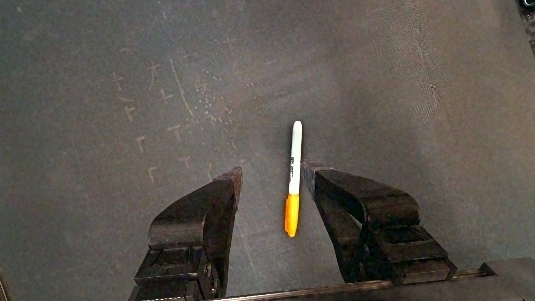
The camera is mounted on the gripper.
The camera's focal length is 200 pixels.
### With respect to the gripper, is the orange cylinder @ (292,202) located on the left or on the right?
Right.

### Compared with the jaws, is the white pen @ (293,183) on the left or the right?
Right.

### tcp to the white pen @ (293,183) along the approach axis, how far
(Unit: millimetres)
56mm.

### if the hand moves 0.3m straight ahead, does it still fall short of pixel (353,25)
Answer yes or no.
No.

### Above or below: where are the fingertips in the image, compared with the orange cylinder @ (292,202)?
Above.

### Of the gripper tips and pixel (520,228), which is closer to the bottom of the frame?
Pixel (520,228).

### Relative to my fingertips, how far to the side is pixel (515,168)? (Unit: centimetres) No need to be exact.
29cm right.

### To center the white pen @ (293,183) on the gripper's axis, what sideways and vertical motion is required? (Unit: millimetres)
31mm right, 65mm down.

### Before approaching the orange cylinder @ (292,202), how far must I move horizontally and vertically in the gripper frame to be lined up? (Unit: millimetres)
29mm right, 84mm down.

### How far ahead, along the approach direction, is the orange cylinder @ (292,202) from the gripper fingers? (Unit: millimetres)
45mm.

